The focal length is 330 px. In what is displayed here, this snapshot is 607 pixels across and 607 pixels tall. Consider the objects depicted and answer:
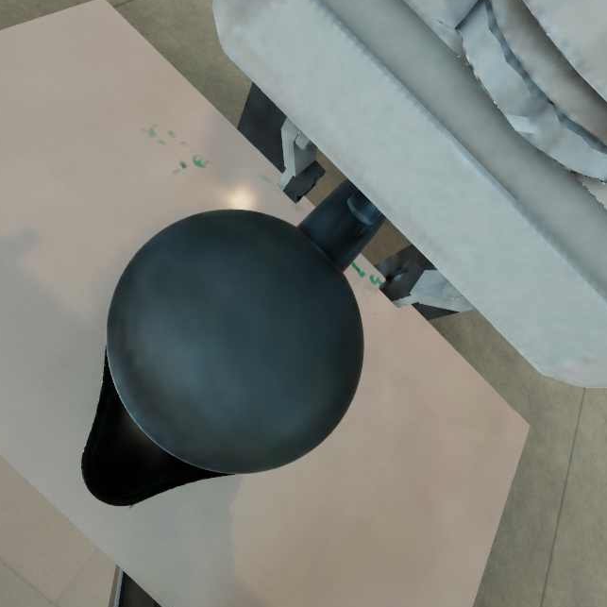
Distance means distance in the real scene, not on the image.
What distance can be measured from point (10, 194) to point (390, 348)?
0.44 meters

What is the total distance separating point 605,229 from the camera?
0.10m

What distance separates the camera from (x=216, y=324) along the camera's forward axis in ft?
0.39

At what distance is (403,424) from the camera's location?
41.0cm

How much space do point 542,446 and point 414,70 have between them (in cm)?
186.1

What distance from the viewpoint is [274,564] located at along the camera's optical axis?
0.31 metres

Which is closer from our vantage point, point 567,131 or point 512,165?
point 567,131

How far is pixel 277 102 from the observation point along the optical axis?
123 millimetres

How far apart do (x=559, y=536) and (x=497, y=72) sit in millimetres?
1917

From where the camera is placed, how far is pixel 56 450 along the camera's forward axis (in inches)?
10.13

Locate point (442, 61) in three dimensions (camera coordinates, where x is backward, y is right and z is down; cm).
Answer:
(-8.9, 3.6, -6.5)

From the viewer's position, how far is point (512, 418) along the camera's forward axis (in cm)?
48.5

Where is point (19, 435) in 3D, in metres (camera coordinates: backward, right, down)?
(-0.248, -0.233, 0.106)

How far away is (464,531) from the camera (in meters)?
0.41

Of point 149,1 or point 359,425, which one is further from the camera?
point 149,1

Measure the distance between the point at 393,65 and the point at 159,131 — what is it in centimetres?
36.1

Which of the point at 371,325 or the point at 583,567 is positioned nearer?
the point at 371,325
